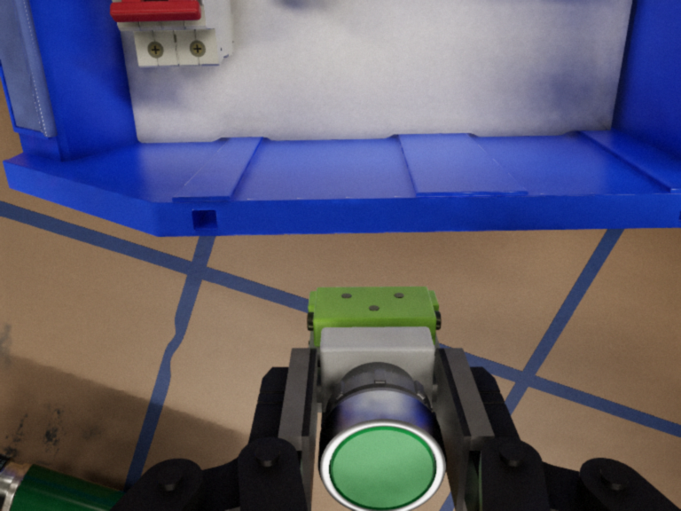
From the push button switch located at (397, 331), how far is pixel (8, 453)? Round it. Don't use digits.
forty-one centimetres

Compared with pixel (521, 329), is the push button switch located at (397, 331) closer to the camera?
yep

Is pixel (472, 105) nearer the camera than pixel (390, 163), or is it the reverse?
pixel (390, 163)

